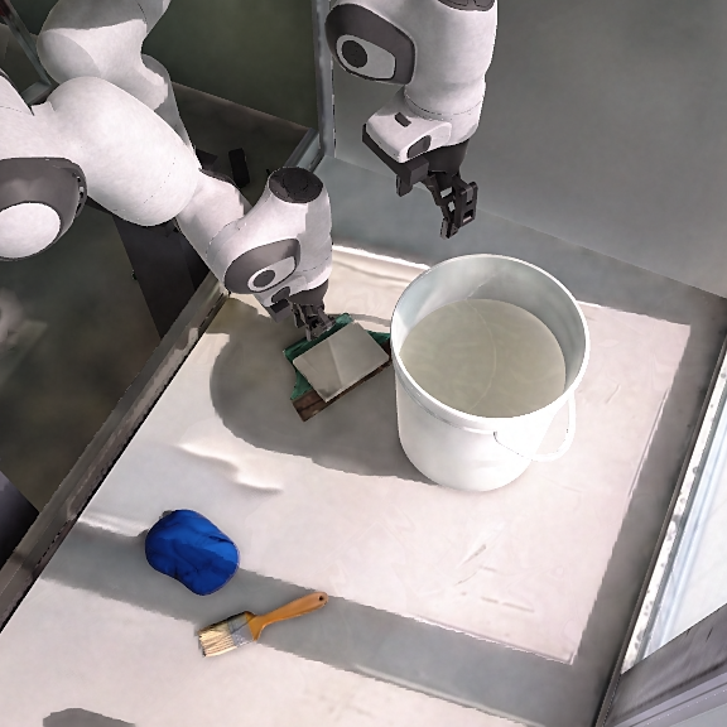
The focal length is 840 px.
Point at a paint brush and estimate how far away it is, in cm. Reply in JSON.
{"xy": [231, 626], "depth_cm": 115.1}
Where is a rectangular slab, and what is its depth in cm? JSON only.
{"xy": [335, 369], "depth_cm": 133.9}
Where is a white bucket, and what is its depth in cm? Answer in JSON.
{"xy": [506, 364], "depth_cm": 114.6}
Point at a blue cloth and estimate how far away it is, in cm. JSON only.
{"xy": [183, 553], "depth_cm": 117.0}
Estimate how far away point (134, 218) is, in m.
0.89
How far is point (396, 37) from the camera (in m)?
0.85
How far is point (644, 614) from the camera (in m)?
1.09
